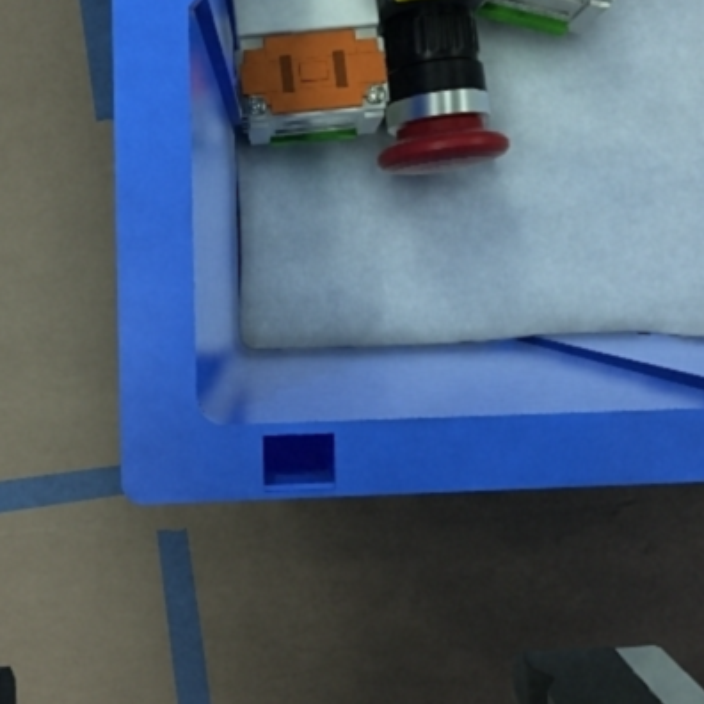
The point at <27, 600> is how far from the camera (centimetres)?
Estimated at 26.6 centimetres.
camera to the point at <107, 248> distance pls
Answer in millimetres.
That's 259 millimetres.
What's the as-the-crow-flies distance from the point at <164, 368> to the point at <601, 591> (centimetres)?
The distance is about 21.6 centimetres.
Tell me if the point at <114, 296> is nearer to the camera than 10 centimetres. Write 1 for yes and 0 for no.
0
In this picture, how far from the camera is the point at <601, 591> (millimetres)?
I'd estimate 289 millimetres.
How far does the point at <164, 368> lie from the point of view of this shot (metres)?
Around 0.125 metres.
